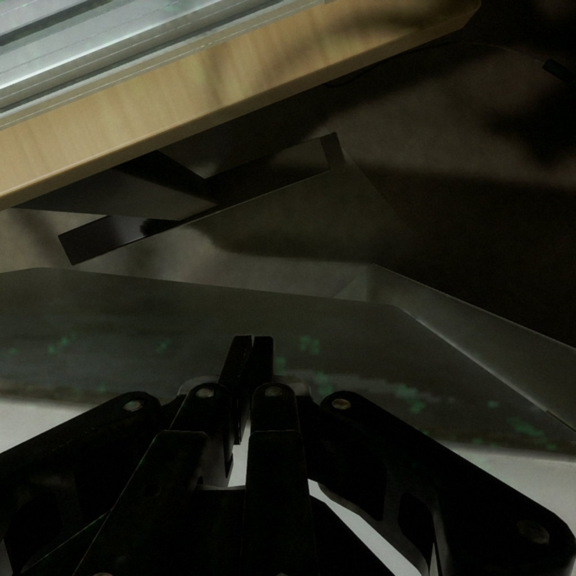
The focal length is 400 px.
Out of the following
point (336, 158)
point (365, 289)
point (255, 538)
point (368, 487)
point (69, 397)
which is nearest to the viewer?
point (255, 538)

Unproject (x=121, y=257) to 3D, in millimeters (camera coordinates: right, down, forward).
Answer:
(-417, -77, 1015)

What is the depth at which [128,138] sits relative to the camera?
23.5 cm

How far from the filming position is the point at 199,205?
30.06 inches

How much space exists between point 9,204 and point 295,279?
794 millimetres

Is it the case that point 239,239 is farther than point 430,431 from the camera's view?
Yes

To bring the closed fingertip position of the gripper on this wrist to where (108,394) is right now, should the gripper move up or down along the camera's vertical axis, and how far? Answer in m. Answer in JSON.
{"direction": "down", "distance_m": 0.030}

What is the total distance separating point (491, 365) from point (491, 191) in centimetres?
77.6

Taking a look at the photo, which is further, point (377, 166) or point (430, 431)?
point (377, 166)

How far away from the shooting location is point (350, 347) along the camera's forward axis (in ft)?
1.210

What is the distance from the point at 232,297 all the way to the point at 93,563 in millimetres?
491

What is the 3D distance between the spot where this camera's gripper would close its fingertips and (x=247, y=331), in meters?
0.231

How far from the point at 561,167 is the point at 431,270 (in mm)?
397

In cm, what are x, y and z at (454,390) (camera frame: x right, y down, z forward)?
(11.9, 7.3, 28.8)

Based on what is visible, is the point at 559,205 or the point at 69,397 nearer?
the point at 69,397

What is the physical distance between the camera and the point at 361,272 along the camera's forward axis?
102.7 cm

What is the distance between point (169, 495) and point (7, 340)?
0.932 ft

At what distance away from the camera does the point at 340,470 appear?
105 mm

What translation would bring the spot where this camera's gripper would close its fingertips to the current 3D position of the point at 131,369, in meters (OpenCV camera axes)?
(-0.088, 0.025, 0.105)

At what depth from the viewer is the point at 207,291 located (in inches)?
22.56

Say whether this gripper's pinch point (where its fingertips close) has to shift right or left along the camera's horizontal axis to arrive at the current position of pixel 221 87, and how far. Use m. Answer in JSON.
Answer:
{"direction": "left", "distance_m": 0.025}

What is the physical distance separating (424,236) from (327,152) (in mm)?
321

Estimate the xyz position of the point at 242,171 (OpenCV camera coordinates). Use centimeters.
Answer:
(-9.7, -24.8, 86.0)

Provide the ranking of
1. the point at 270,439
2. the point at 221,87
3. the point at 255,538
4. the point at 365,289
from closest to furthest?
the point at 255,538
the point at 270,439
the point at 221,87
the point at 365,289

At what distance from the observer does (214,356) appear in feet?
0.996

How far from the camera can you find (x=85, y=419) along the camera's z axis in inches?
3.91

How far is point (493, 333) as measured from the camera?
15.75 inches
